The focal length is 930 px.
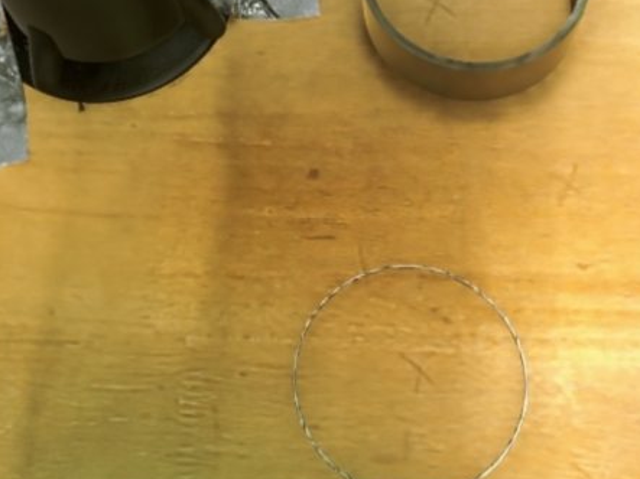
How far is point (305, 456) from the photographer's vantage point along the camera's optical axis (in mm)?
313

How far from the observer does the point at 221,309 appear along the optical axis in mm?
327

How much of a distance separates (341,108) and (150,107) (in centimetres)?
7.2

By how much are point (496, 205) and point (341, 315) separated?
6.8 centimetres

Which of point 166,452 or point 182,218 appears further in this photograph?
point 182,218

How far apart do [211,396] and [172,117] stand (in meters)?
0.105

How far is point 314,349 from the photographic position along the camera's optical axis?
322 millimetres

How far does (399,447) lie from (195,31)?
0.171m

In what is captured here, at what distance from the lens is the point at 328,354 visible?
0.322 m

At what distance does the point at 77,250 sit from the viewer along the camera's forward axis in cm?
33.3

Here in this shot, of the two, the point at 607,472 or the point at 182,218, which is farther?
the point at 182,218

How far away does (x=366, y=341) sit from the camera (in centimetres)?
32.3

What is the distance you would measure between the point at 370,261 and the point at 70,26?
0.440ft

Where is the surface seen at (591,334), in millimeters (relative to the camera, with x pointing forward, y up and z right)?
(323, -32, 92)

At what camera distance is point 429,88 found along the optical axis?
1.129 feet

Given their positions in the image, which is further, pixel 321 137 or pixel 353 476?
pixel 321 137

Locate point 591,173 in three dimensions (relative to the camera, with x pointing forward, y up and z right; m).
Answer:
(0.338, 0.024, 0.097)

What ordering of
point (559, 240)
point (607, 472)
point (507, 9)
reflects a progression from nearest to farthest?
1. point (607, 472)
2. point (559, 240)
3. point (507, 9)

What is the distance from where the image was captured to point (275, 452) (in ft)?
1.028

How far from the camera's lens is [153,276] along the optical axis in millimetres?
330

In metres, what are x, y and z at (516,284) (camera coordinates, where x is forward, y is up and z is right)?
(0.328, -0.016, 0.068)

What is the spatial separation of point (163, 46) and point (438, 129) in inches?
4.23

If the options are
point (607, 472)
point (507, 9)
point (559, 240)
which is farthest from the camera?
point (507, 9)
